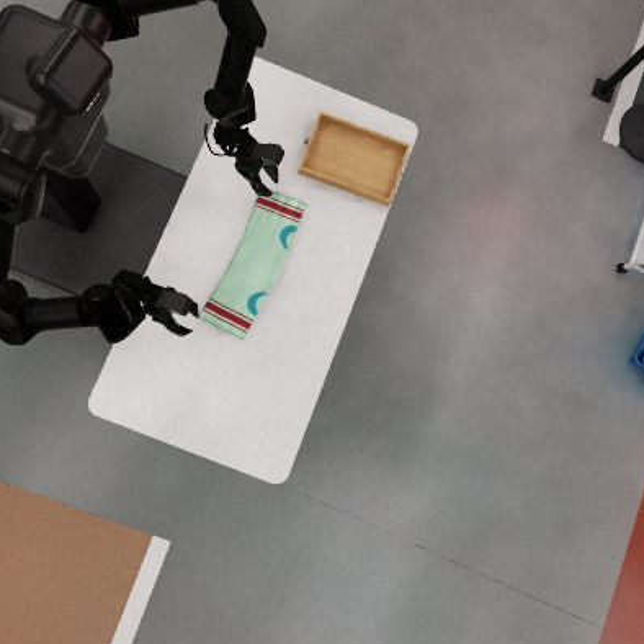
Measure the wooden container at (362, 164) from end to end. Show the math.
Actual size: about 31.4 cm
Opposite edges: (304, 140), (400, 175)
Apparent size = sqrt((400 - 304)^2 + (175 - 140)^2) = 102 px
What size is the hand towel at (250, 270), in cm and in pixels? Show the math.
Actual size: about 45.3 cm
Opposite edges: (221, 330), (287, 196)
Apparent size = sqrt((287 - 221)^2 + (330 - 196)^2) = 149 px
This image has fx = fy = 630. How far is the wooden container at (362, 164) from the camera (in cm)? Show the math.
Distance = focal length * actual size / apparent size = 630 * 31.4 / 102 = 193.9 cm
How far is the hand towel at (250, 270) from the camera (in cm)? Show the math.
Distance = focal length * actual size / apparent size = 630 * 45.3 / 149 = 191.5 cm
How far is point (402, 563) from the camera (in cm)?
257.8
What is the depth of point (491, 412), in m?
2.715
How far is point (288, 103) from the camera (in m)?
1.973
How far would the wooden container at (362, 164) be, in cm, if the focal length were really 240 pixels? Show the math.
Distance = focal length * actual size / apparent size = 240 * 31.4 / 102 = 73.9 cm
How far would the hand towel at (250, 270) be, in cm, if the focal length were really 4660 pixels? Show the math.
Distance = focal length * actual size / apparent size = 4660 * 45.3 / 149 = 1416.8 cm
